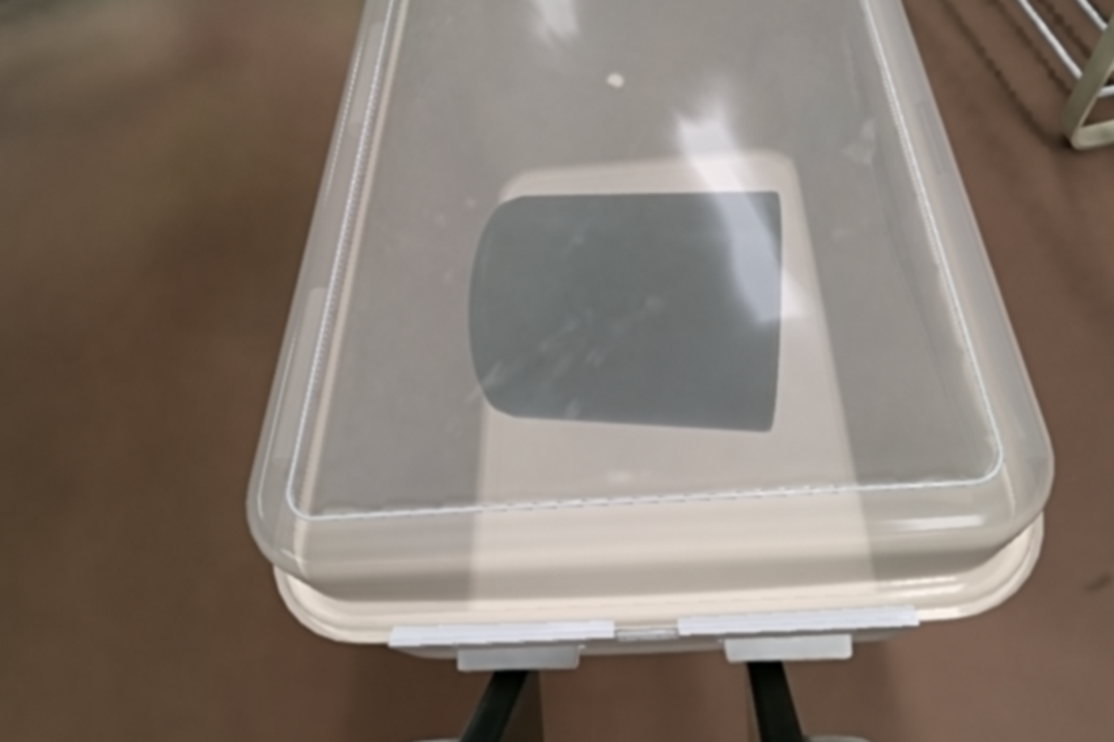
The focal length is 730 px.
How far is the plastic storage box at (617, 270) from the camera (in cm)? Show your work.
True size: about 13.4 cm
Opposite edges: (289, 312), (977, 226)
Apparent size = sqrt((977 - 289)^2 + (312 - 226)^2) = 693 px
Distance = focal length * true size / apparent size = 730 * 13.4 / 693 = 14.1 cm
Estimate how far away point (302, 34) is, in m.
0.408
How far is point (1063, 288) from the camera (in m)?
0.278
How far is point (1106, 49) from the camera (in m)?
0.271
